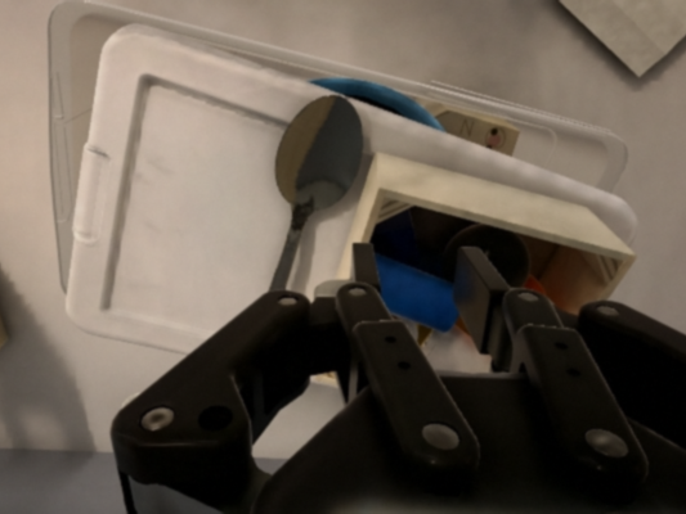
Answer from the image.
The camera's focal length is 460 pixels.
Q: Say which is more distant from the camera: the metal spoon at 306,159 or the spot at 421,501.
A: The metal spoon at 306,159.
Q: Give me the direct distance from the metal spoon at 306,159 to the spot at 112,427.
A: About 215 millimetres.
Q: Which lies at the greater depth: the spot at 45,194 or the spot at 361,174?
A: The spot at 45,194.
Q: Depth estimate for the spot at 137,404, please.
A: About 81 millimetres.
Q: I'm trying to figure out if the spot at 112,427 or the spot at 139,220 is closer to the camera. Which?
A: The spot at 112,427.
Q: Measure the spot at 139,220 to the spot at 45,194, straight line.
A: About 175 millimetres.
